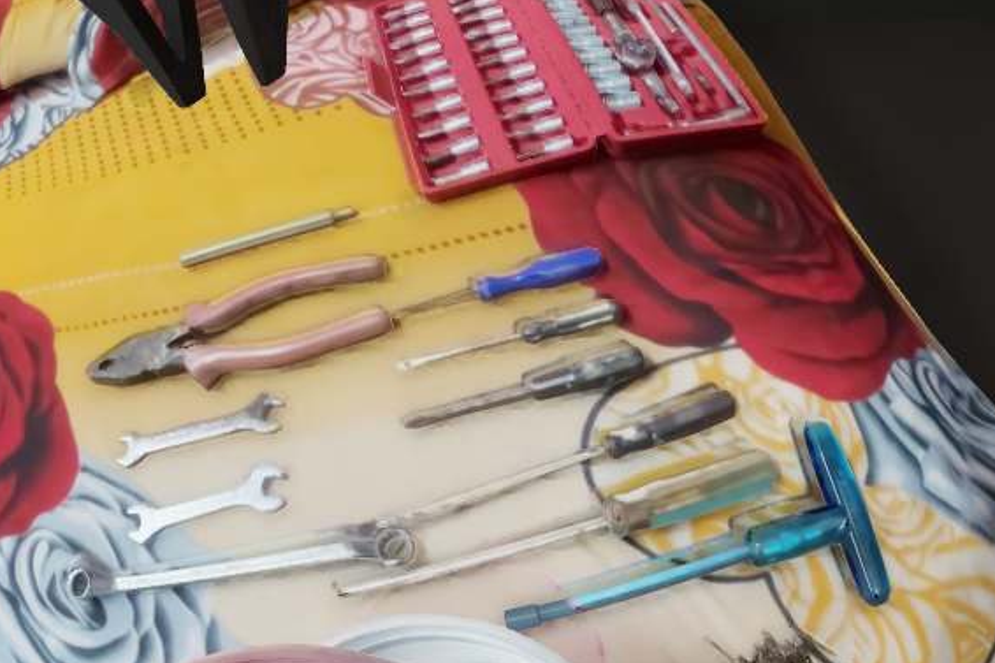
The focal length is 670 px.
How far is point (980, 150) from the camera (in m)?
1.14
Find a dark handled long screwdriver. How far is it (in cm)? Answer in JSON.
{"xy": [616, 449], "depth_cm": 34.0}
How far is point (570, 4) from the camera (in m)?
0.51
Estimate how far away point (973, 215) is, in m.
1.05
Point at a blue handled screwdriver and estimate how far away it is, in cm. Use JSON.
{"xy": [496, 285], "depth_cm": 38.9}
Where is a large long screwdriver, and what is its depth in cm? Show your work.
Position in the image: (753, 477)
Endpoints: (409, 583), (775, 465)
Size in pixels = √((775 - 409)² + (583 - 465)²) = 385 px
Physical size ≈ 19.6 cm
Distance = focal length · physical size / size in pixels = 670 · 19.6 / 385 = 34.1 cm
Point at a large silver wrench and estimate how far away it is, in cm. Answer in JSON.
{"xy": [338, 553], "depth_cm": 32.8}
